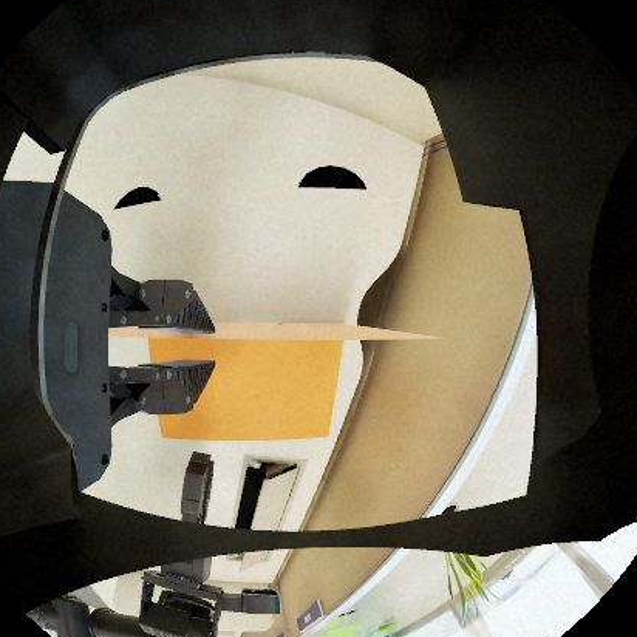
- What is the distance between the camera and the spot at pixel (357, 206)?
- 44.2 cm
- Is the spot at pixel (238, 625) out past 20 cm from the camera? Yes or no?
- Yes
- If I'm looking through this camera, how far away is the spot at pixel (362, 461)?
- 48.2 cm
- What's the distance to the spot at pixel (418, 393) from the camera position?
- 39.1 cm
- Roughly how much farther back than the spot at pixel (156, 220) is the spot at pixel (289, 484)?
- 18.2 cm
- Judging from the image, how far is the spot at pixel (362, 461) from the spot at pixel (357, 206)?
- 46.6 cm
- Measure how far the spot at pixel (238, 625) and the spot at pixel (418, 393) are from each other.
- 97.3 cm
